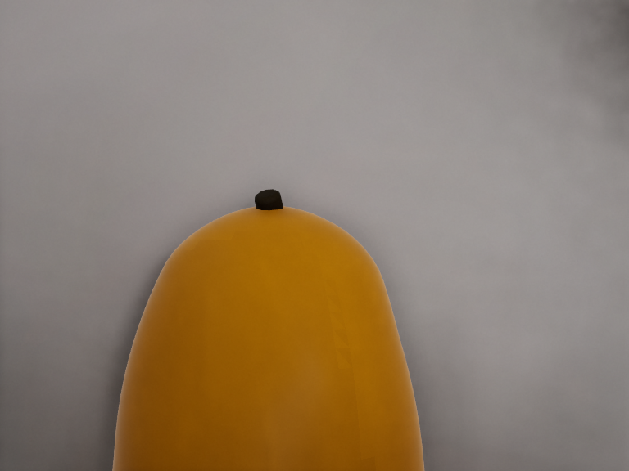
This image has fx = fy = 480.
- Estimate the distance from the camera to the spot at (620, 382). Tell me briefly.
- Roughly 111 millimeters from the viewpoint.
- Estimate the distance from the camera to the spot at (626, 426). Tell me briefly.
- Roughly 110 millimeters from the viewpoint.
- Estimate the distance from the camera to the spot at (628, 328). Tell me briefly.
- Roughly 113 millimeters from the viewpoint.
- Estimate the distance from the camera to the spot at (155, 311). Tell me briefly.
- Roughly 77 millimeters from the viewpoint.
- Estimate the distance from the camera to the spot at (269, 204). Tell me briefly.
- Roughly 82 millimeters from the viewpoint.
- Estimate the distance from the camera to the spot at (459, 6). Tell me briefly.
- Roughly 122 millimeters from the viewpoint.
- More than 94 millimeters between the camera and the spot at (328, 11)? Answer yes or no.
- Yes.
